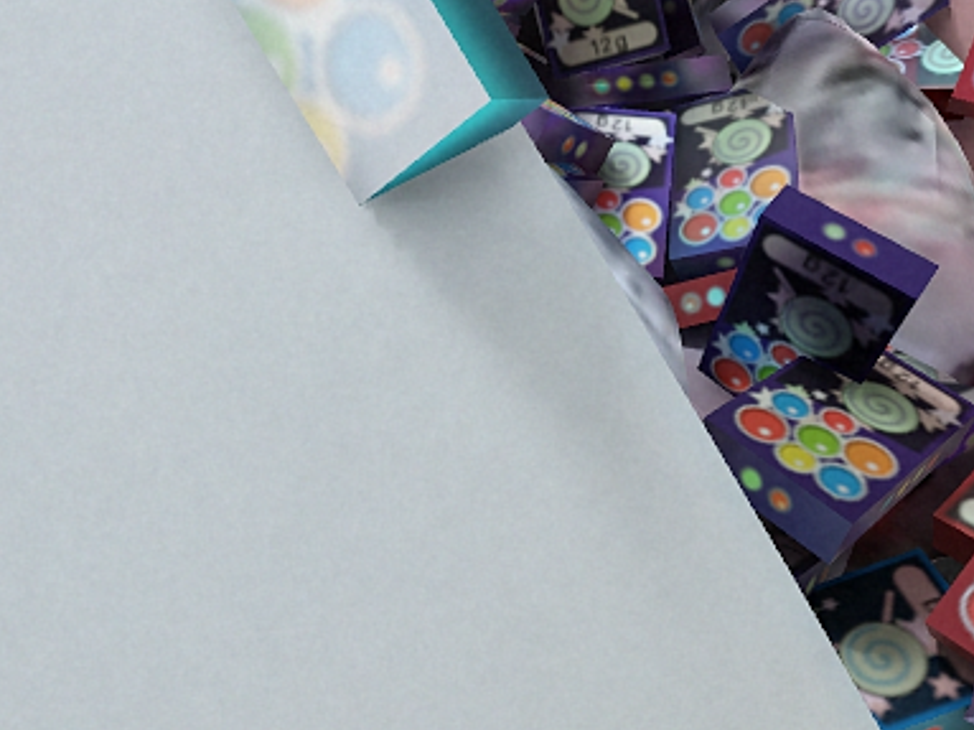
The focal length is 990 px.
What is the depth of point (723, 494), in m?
0.117
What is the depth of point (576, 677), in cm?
11.0
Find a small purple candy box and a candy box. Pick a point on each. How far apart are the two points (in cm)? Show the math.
Small purple candy box: pixel (848, 446), depth ≈ 26.3 cm
Candy box: pixel (405, 3), depth ≈ 10.1 cm
Difference in the image plane ≈ 11.1 cm
Depth difference = 26.3 − 10.1 = 16.2 cm
Straight-line distance = √(difference in the image plane² + depth difference²) = √(11.1² + 16.2²) = 19.6 cm
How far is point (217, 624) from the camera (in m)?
0.100
